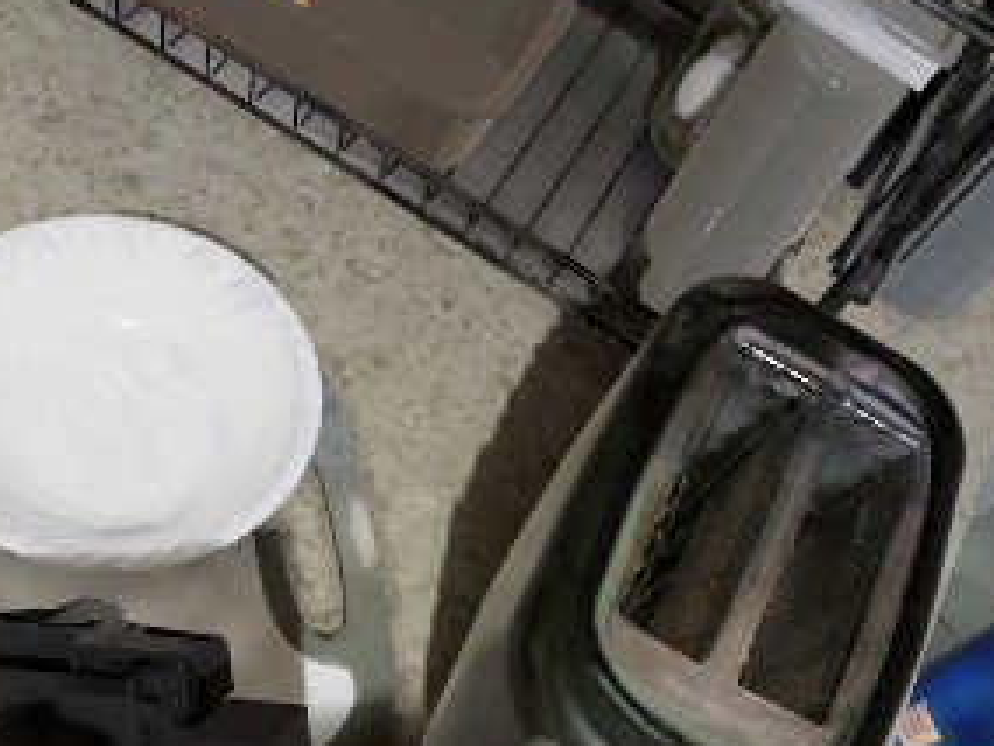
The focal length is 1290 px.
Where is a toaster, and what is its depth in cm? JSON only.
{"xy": [687, 544], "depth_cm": 62.1}
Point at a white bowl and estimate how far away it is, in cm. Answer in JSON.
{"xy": [29, 415], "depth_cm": 60.5}
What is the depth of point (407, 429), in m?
0.68
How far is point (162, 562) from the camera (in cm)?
55.4
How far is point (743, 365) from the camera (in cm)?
54.2
